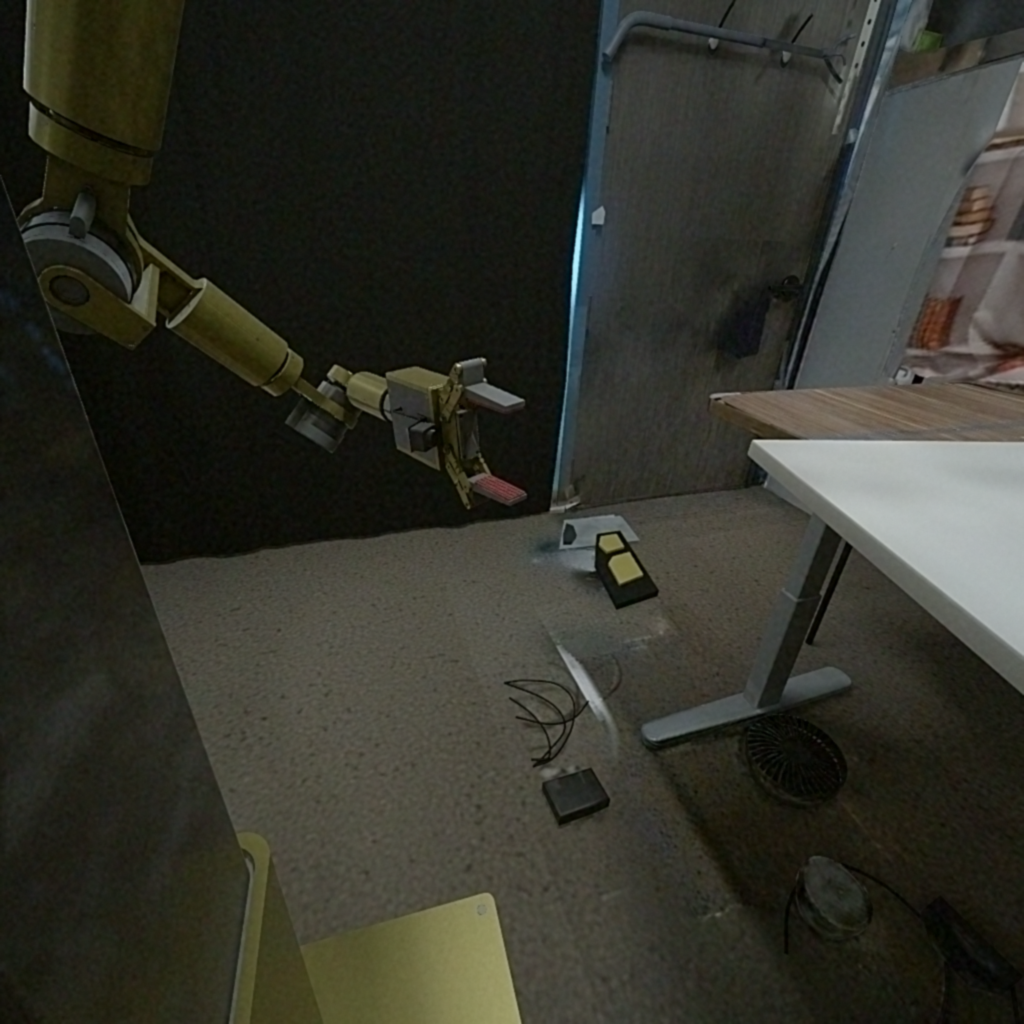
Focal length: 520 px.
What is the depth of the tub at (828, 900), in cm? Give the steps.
Physical span ≈ 12.5 cm
Opposite edges: (806, 922), (854, 875)
Apparent span = √((854 − 806)² + (922 − 875)²) = 67 px
Distance = focal length × physical span / apparent span = 520 × 12.5 / 67 = 97.0 cm
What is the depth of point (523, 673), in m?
1.46
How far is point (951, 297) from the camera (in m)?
1.10
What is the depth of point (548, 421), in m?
2.08
